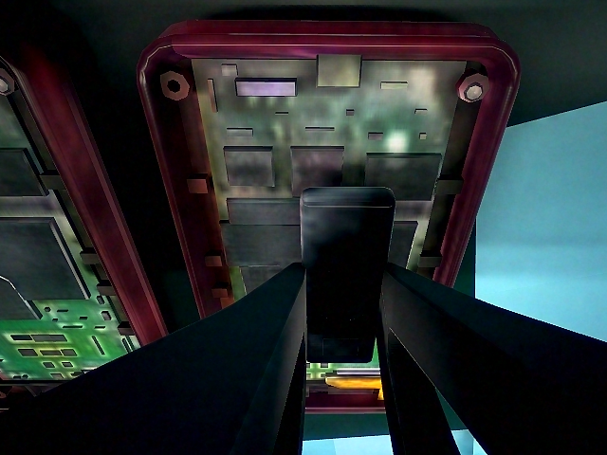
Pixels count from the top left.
Q1. Depth comparison between the spot at pixel (45, 341) and the spot at pixel (482, 124): which is farther?
Options: the spot at pixel (482, 124) | the spot at pixel (45, 341)
A1. the spot at pixel (45, 341)

Q2. How much larger is the depth of the spot at pixel (540, 265) than that of the spot at pixel (472, 212)?
Options: 0.026 metres | 0.009 metres | 0.015 metres
A2. 0.026 metres

Q3. How far does the black rectangular block at (342, 264) lie from the point of view of this shot?
Options: 0.067 metres | 0.037 metres
A3. 0.067 metres

